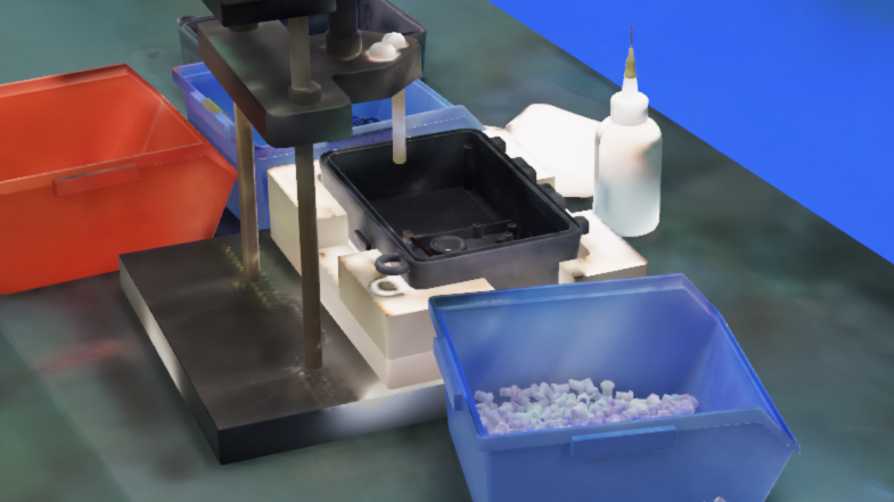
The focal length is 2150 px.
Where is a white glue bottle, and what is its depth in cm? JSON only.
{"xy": [631, 208], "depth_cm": 117.8}
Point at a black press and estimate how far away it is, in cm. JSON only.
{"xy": [240, 319], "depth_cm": 105.9}
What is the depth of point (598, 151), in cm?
117.2
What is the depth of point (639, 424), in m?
0.891
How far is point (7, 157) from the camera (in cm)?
120.4
